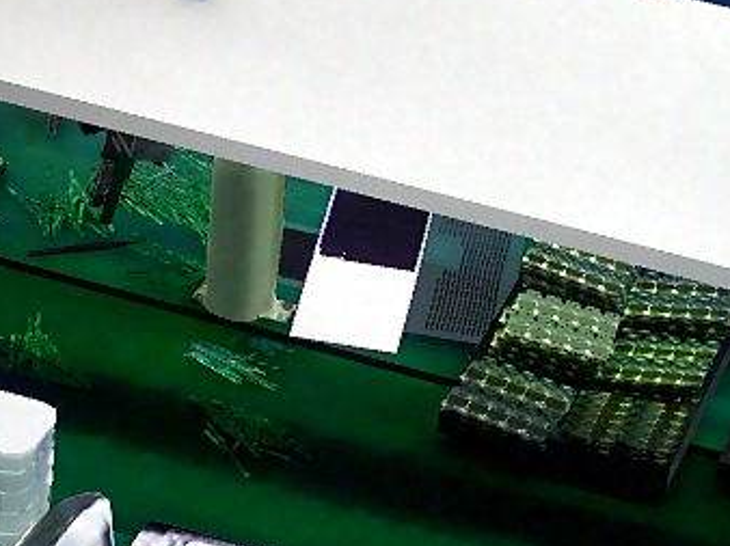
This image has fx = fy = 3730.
If I'm looking through this camera, how far away is the black white sheet at pixel (374,311)? -> roughly 3.77 metres
If I'm looking through this camera, how far away is the spot at (653,184)? -> roughly 3.14 metres
If I'm looking through this camera, how far away is the post at pixel (240,277)? -> roughly 3.71 metres
If I'm looking through this camera, how far away is the spot at (603,184)? -> roughly 3.13 metres
If I'm looking through this camera, how far away is the spot at (208,495)? -> roughly 3.49 metres
If I'm looking through this camera, how far away is the spot at (519,98)? -> roughly 3.25 metres
Depth estimate for the spot at (212,33), please. -> roughly 3.29 metres
Along the viewing direction, how far away is the spot at (338,33)? -> roughly 3.32 metres
